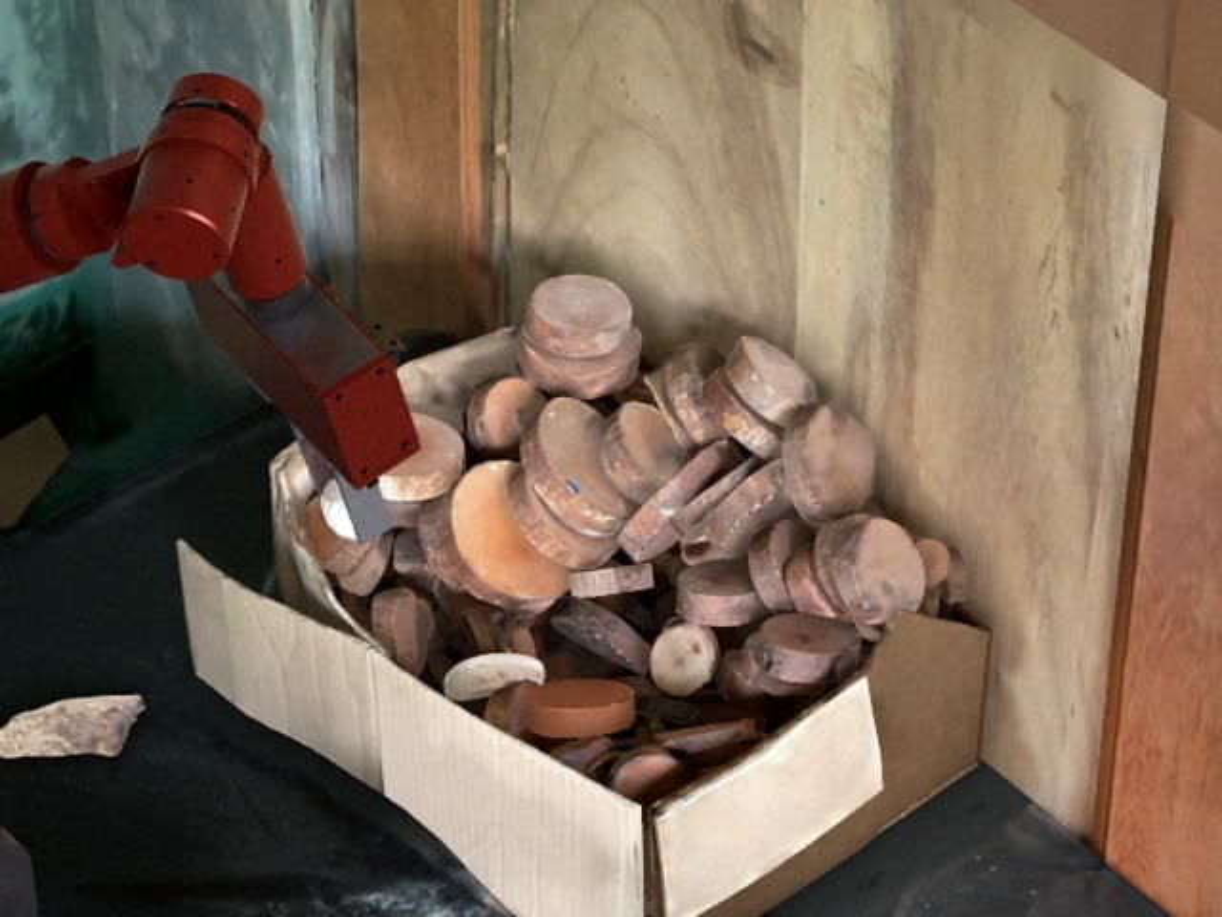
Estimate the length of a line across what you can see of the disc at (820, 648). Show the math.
True size ≈ 5.8 cm
Opposite edges: (756, 648), (861, 648)
Size in pixels = 861 - 756 = 105 px
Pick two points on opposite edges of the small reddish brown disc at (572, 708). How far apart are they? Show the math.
True size ≈ 6.1 cm
Opposite edges: (525, 712), (633, 704)
Size in pixels = √((633 - 525)² + (712 - 704)²) = 108 px
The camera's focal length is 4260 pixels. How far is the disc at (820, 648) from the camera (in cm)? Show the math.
Depth = focal length × true size / size in pixels = 4260 × 5.8 / 105 = 235.3 cm
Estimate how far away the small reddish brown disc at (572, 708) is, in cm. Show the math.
Depth = focal length × true size / size in pixels = 4260 × 6.1 / 108 = 240.6 cm
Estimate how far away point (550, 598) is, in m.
2.48
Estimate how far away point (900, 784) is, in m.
2.45
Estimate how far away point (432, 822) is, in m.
2.43
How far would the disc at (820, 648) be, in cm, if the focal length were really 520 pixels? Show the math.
Depth = focal length × true size / size in pixels = 520 × 5.8 / 105 = 28.7 cm
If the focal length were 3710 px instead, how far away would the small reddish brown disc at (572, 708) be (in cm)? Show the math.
Depth = focal length × true size / size in pixels = 3710 × 6.1 / 108 = 209.5 cm
